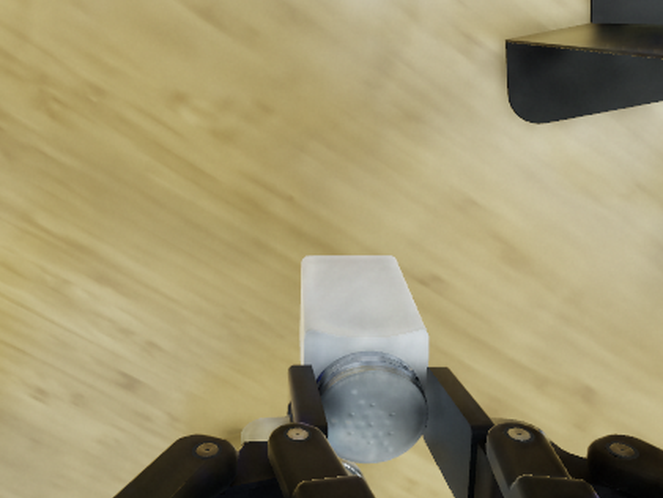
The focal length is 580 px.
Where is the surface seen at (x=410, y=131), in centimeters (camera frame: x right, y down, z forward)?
(3.4, -5.2, 25.9)

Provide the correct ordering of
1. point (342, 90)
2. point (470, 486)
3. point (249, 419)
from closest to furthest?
point (470, 486) → point (342, 90) → point (249, 419)

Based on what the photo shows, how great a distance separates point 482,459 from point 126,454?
0.783 ft

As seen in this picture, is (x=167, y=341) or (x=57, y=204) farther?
(x=167, y=341)

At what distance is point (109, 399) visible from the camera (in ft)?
0.97

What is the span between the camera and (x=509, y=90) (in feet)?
0.83

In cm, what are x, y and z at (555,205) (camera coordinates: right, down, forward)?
(10.2, -2.1, 28.2)

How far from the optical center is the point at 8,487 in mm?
313

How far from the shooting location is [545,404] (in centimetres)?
32.8

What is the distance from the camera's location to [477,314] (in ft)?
0.99

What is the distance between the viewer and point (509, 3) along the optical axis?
9.54 inches

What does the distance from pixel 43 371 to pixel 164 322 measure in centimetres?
6.9

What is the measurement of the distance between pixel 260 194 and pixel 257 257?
1.23 inches

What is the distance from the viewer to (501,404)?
0.33 m

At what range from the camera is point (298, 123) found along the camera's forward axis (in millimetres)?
251

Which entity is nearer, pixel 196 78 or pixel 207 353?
pixel 196 78

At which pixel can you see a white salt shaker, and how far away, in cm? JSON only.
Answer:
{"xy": [350, 322], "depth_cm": 17.0}

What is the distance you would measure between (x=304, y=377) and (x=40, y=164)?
166 mm
